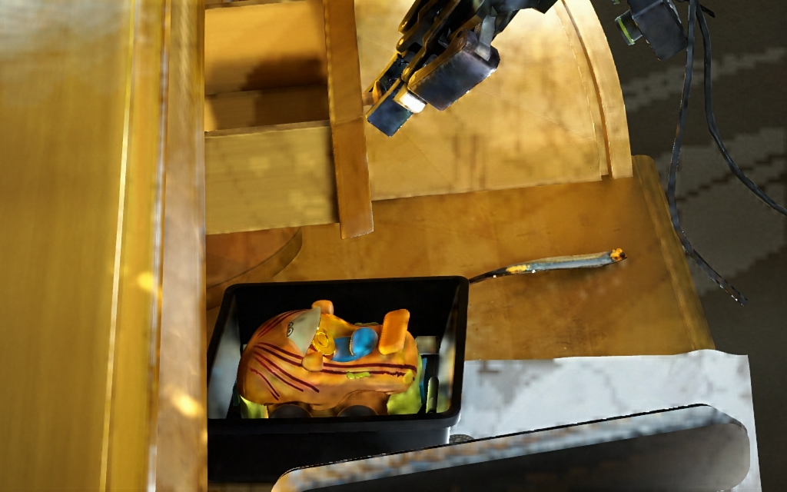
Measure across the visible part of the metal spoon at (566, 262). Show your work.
Physical span ≈ 11.4 cm
Edges: (475, 275), (626, 255)
Span in the image = √((626 − 475)² + (275 − 255)²) = 152 px
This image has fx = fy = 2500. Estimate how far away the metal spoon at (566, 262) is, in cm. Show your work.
Distance from the camera = focal length × physical span ÷ span in the image = 2500 × 11.4 ÷ 152 = 187.5 cm
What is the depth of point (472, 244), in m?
1.82
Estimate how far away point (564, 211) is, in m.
1.86
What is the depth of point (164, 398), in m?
1.02
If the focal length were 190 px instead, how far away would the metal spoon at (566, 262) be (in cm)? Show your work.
Distance from the camera = focal length × physical span ÷ span in the image = 190 × 11.4 ÷ 152 = 14.2 cm
